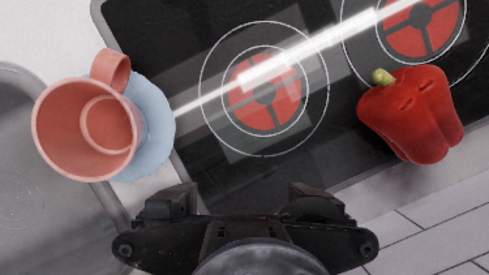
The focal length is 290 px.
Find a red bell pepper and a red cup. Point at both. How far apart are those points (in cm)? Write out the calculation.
Red bell pepper: pixel (407, 125), depth: about 16.9 cm
Red cup: pixel (72, 116), depth: about 18.9 cm
Gap in the image plane: about 20.5 cm
Depth gap = 18.9 - 16.9 = 2.0 cm
Total distance = sqrt(gap in the image plane^2 + depth gap^2) = sqrt(20.5^2 + 2.0^2) = 20.6 cm
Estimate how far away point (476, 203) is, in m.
0.199
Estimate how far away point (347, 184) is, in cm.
22.3
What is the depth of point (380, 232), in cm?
21.8
